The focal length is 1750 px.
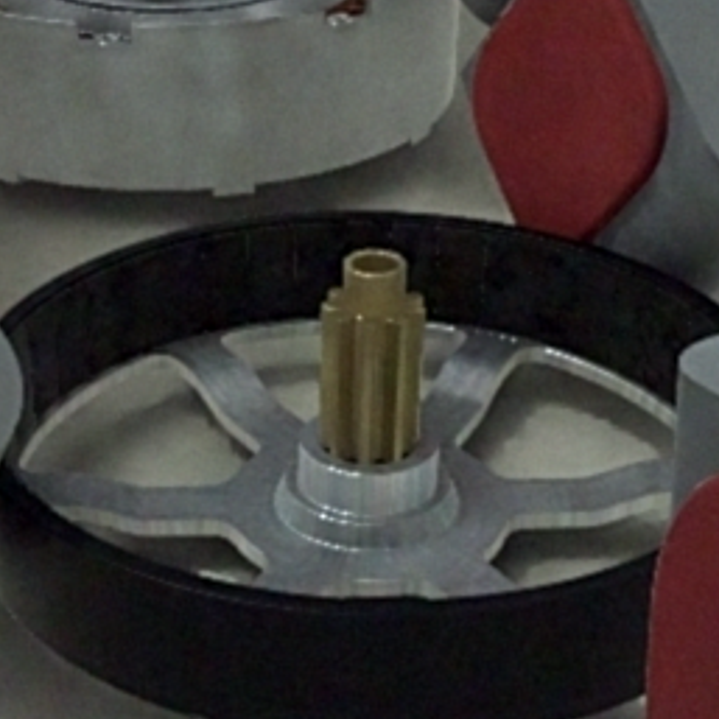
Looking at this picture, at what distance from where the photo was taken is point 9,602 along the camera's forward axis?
6.59 inches

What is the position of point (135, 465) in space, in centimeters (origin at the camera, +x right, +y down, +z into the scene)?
(-2.7, 1.3, 20.8)

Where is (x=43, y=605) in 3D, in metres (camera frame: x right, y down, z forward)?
(-0.030, 0.023, 0.161)

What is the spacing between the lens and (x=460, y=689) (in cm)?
15.0

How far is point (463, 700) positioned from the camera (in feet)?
0.49

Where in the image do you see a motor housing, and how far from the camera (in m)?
[51, 65], 0.257 m

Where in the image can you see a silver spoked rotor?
(376, 303)

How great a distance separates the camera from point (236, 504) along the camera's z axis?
0.620 ft

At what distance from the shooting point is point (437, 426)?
0.20 m

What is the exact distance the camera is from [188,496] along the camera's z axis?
19.0cm

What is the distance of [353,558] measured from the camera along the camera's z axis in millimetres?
181

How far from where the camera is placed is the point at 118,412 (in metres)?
0.22
